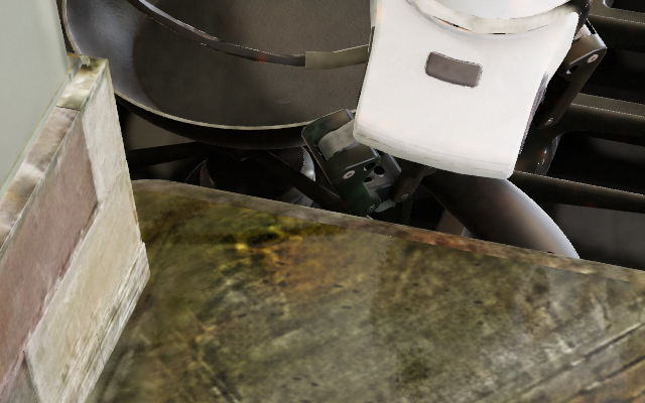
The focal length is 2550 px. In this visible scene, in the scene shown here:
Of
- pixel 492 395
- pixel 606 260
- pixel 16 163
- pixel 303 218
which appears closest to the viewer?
pixel 16 163

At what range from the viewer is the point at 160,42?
1.263 meters

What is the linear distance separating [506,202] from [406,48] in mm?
148

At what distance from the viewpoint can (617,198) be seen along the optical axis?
1.174 m

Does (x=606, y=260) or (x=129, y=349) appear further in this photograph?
(x=606, y=260)

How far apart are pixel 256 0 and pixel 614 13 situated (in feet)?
0.604

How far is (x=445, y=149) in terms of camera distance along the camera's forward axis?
0.958 metres

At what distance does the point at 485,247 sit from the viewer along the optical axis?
100.1 centimetres

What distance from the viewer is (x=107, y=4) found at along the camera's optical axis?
1.264m

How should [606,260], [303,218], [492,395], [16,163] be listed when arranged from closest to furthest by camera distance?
[16,163] < [492,395] < [303,218] < [606,260]

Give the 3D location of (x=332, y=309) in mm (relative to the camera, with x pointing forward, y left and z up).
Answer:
(984, -4, -42)

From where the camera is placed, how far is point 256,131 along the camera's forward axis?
1.161 meters

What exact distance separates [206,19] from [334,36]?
2.61 inches

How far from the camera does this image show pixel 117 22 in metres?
1.264

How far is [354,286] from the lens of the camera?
99.1 cm

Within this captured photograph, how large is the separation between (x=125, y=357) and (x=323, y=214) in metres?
0.104

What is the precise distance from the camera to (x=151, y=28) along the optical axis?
1.271 metres

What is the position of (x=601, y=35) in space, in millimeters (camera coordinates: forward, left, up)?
(1263, -138, 82)

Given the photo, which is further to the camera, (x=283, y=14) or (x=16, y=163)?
(x=283, y=14)

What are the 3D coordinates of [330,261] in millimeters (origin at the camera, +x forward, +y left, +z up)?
(1001, -3, -24)

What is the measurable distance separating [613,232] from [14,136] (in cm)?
43.4

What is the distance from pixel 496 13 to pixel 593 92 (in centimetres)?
35.9
